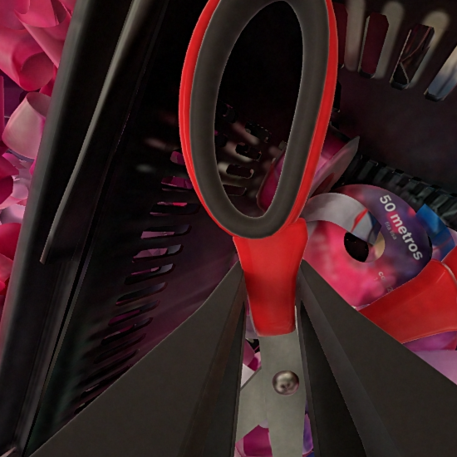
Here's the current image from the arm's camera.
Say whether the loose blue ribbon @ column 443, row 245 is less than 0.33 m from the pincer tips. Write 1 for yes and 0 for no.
1
